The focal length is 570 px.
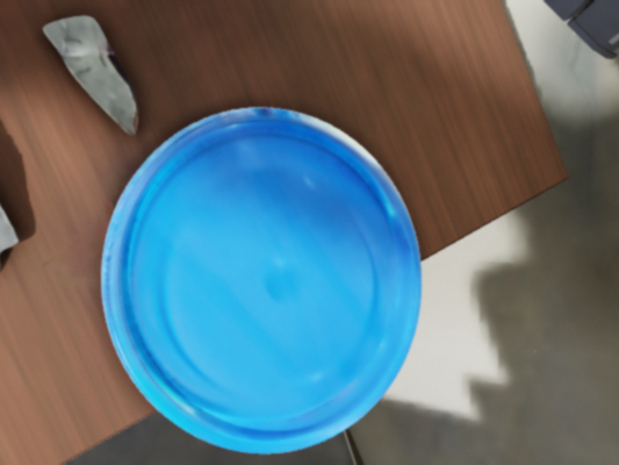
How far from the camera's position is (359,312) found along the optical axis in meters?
0.343

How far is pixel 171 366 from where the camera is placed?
0.289 metres

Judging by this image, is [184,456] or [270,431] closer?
[270,431]

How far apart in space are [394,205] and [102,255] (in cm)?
17.6

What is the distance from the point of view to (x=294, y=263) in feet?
1.074

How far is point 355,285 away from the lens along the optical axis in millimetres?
344

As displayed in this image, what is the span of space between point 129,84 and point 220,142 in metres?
0.055

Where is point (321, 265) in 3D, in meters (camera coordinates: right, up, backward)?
(0.007, -0.020, -0.335)

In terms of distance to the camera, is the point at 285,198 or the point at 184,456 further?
the point at 184,456

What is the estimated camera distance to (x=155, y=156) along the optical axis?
29.2cm

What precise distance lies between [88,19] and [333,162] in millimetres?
155

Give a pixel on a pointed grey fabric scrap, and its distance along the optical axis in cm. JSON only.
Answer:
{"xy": [74, 43], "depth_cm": 28.5}

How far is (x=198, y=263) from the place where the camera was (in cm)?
30.2

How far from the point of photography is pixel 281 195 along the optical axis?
1.078 feet

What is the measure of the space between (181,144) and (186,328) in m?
0.096

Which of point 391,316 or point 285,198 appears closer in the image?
point 285,198

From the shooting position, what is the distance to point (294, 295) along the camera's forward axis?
325mm

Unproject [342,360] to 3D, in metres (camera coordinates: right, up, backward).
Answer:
(0.019, -0.076, -0.334)
